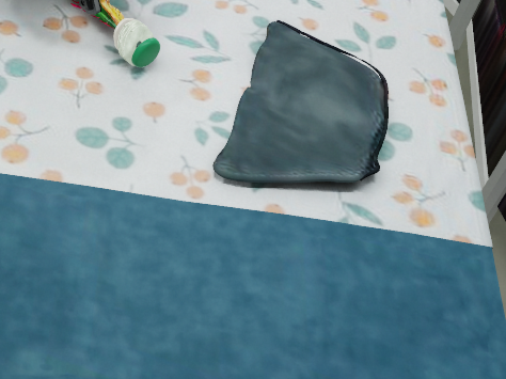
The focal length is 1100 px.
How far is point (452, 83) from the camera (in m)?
1.292
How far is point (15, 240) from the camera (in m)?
1.028
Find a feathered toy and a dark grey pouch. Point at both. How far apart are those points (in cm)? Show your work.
Feathered toy: at (126, 36), depth ≈ 118.6 cm
Dark grey pouch: at (342, 128), depth ≈ 119.0 cm
Gap across the image ≈ 25.3 cm
Depth gap = 119.0 − 118.6 = 0.4 cm
Straight-line distance = √(gap across the image² + depth gap²) = √(25.3² + 0.4²) = 25.3 cm
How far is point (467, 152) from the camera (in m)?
1.221
